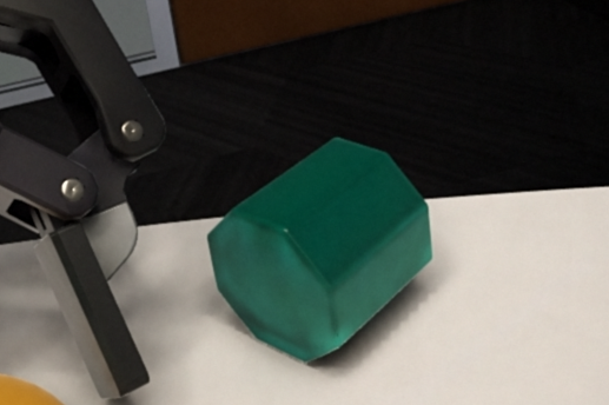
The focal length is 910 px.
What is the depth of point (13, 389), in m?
0.20
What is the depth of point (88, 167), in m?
0.20
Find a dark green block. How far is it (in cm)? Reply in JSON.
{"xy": [332, 256], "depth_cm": 20.1}
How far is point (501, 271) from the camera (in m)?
0.24
